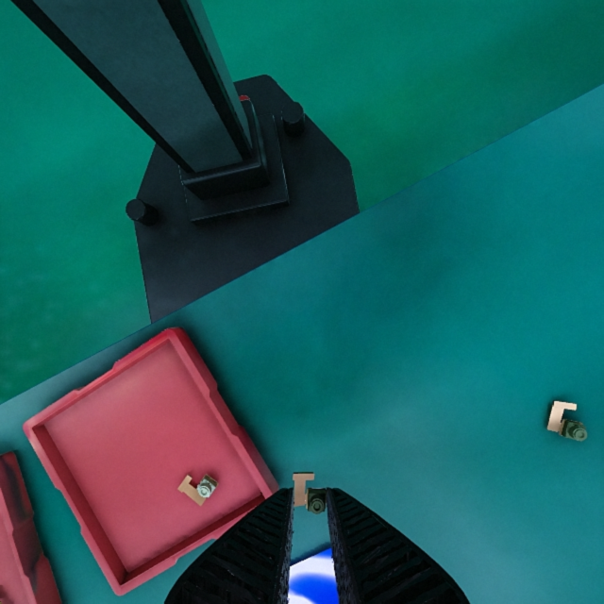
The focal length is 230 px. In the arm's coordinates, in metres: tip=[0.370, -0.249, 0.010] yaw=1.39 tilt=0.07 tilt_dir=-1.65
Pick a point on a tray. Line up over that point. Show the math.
Tray: at (117, 490)
Where the gripper would land: (311, 462)
Gap right in the image ~ -0.103 m
Gap up in the image ~ -0.016 m
Image right, in the arm's axes = (cos(yaw), sin(yaw)) = (cos(1.39), sin(1.39)) = (0.180, 0.984)
Image up, in the arm's axes = (-sin(yaw), cos(yaw)) = (-0.984, 0.180)
Move = gap right * image right + gap up * image up = -0.103 * (0.180, 0.984) + (-0.016) * (-0.984, 0.180) = (-0.003, -0.104) m
New position = tip + move = (0.370, -0.249) + (-0.003, -0.104) = (0.367, -0.353) m
Length of the move = sqrt((-0.003)**2 + (-0.104)**2) = 0.104 m
Already lined up (within 0.02 m)? 0.104 >= 0.02, so no
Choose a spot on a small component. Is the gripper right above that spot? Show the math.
Small component: at (567, 428)
Where the gripper would land: (311, 462)
Gap right in the image ~ 0.121 m
Gap up in the image ~ 0.024 m
Image right, in the arm's axes = (cos(yaw), sin(yaw)) = (cos(1.39), sin(1.39)) = (0.180, 0.984)
Image up, in the arm's axes = (-sin(yaw), cos(yaw)) = (-0.984, 0.180)
Move = gap right * image right + gap up * image up = 0.121 * (0.180, 0.984) + 0.024 * (-0.984, 0.180) = (-0.002, 0.123) m
New position = tip + move = (0.370, -0.249) + (-0.002, 0.123) = (0.368, -0.126) m
Length of the move = sqrt((-0.002)**2 + 0.123**2) = 0.123 m
Lined up (within 0.02 m)? 0.123 >= 0.02, so no
